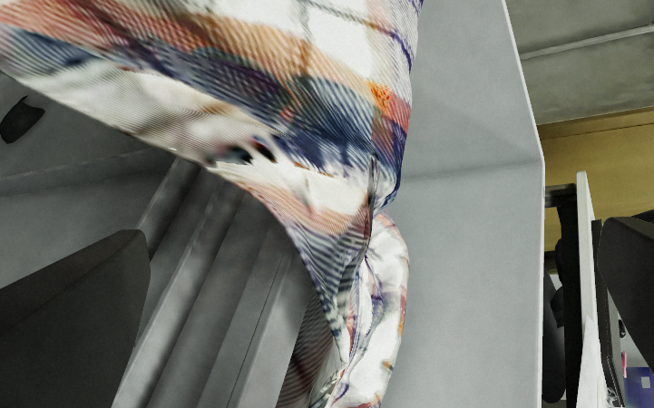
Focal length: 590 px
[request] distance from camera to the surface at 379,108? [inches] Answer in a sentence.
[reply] The camera is separated from the surface at 379,108 by 7.9 in.
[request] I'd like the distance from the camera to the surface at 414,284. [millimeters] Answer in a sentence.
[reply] Seen from the camera, the surface at 414,284 lies at a depth of 636 mm.
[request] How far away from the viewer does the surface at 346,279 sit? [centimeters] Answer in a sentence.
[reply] The surface at 346,279 sits 16.9 cm from the camera.
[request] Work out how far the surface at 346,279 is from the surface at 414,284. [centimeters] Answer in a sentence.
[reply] The surface at 414,284 lies at a distance from the surface at 346,279 of about 47.9 cm.
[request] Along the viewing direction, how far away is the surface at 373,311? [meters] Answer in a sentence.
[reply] Relative to the camera, the surface at 373,311 sits at a depth of 0.526 m.
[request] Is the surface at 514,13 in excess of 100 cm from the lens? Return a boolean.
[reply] True
